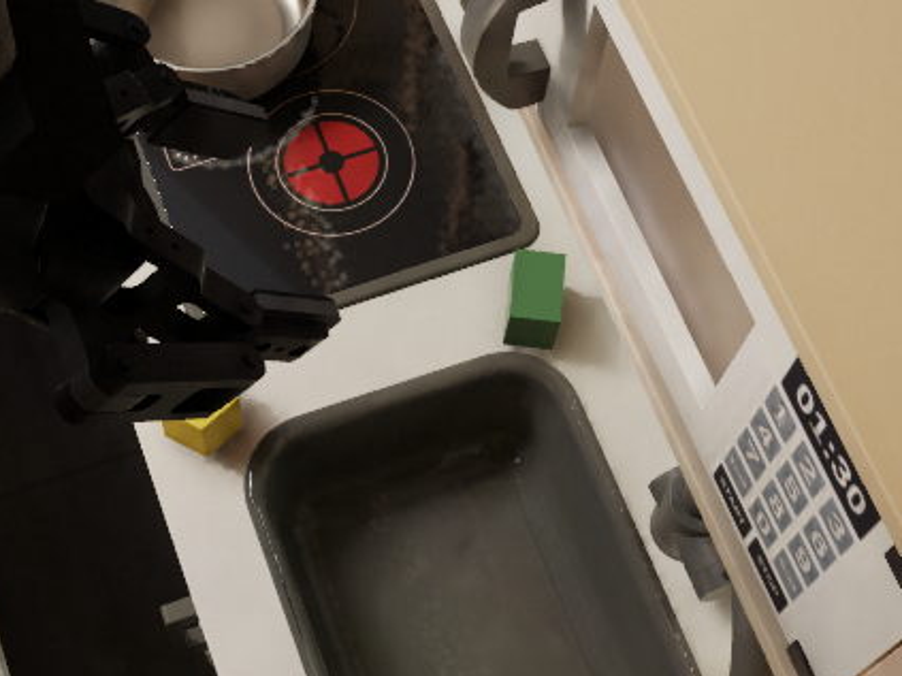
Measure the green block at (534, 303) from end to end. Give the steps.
Real size: about 5.1 cm
Edge pixels: (530, 347), (539, 252)
Size in the image = sqrt((539 - 530)^2 + (347 - 252)^2) = 95 px
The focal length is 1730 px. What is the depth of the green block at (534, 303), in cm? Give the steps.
Depth = focal length * real size / size in the image = 1730 * 5.1 / 95 = 92.9 cm
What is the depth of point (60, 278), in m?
0.454
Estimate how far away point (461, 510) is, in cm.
93.7
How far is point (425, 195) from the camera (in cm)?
94.0
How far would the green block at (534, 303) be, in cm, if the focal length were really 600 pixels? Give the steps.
Depth = focal length * real size / size in the image = 600 * 5.1 / 95 = 32.2 cm
